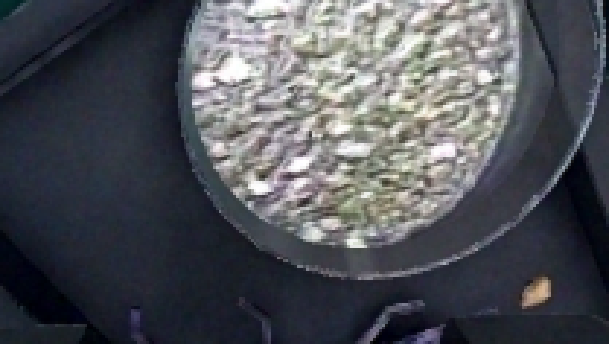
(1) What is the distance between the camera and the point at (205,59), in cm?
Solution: ~12.2 centimetres
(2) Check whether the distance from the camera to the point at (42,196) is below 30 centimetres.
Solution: yes
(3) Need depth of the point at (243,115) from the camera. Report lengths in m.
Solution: ~0.130 metres
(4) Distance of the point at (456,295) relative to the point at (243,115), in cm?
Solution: ~12.0 centimetres
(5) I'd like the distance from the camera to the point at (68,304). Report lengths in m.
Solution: ~0.166 metres
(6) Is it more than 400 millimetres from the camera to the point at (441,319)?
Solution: no
